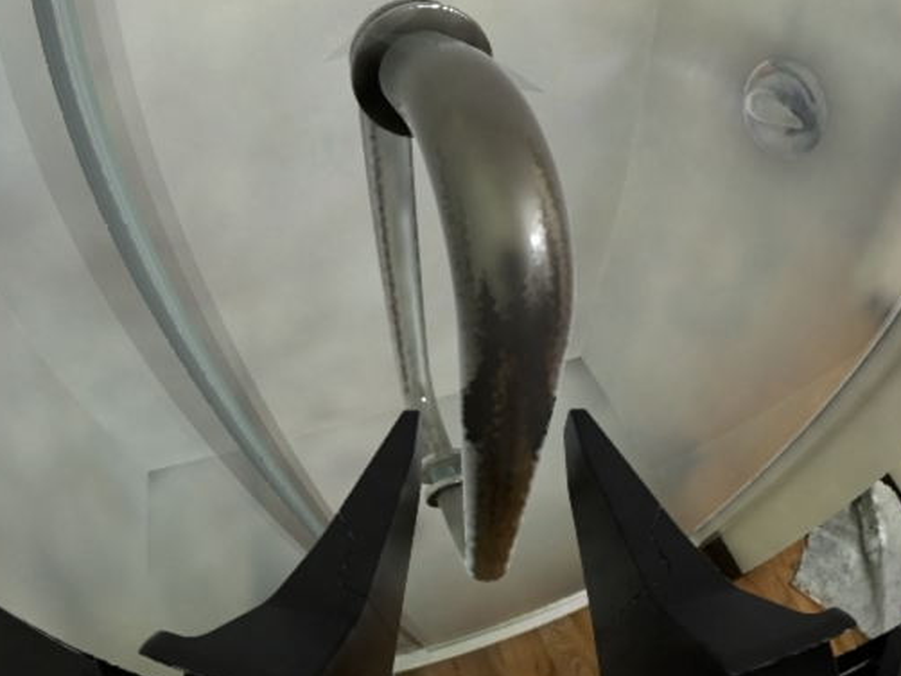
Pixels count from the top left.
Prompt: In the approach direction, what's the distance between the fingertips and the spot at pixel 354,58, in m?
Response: 0.022 metres

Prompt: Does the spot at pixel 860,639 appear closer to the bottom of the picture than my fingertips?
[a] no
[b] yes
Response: b

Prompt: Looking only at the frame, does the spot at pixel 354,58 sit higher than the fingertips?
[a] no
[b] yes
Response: b

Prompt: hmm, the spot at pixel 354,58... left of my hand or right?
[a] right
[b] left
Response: b

